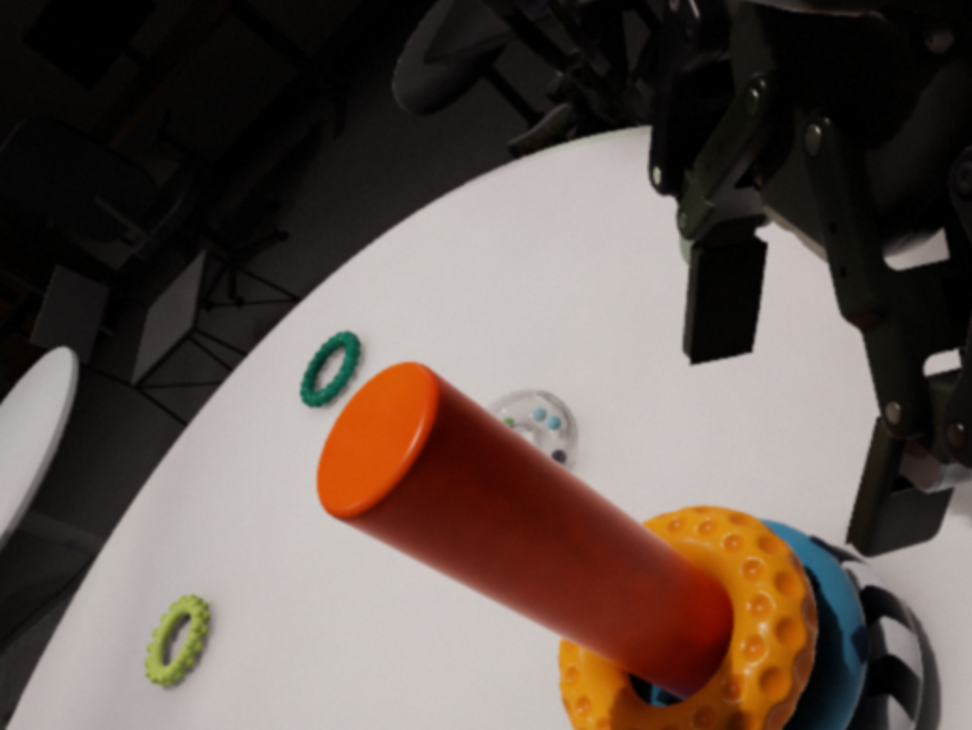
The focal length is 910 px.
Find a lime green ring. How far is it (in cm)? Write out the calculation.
Pixel: (190, 646)
Edge pixels: (159, 686), (194, 595)
Apparent size = sqrt((194 - 159)**2 + (686 - 595)**2) = 97 px
Real size ~ 6.8 cm
Distance = focal length * real size / apparent size = 910 * 6.8 / 97 = 63.8 cm
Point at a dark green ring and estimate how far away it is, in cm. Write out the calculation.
Pixel: (318, 363)
Edge pixels: (304, 403), (357, 335)
Apparent size = sqrt((357 - 304)**2 + (403 - 335)**2) = 86 px
Real size ~ 6.3 cm
Distance = focal length * real size / apparent size = 910 * 6.3 / 86 = 66.7 cm
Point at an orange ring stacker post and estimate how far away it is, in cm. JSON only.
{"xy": [466, 483], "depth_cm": 20.1}
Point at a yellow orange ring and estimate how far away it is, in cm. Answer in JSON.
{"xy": [706, 721], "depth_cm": 25.3}
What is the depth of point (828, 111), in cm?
18.0
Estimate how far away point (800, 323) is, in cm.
39.4
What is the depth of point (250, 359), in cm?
82.5
